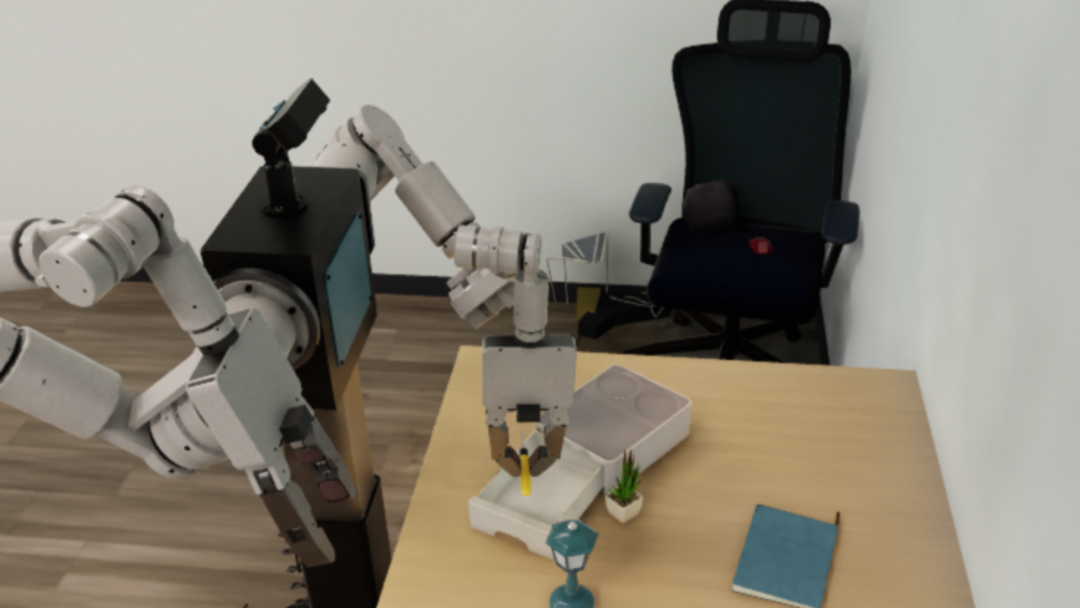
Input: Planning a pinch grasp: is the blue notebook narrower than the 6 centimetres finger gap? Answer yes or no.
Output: no
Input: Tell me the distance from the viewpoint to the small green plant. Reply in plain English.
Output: About 201 centimetres from the camera.
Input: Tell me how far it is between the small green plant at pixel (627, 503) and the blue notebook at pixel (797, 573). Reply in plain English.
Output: That's roughly 32 centimetres.
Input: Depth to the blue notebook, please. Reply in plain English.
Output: The blue notebook sits about 191 centimetres away.
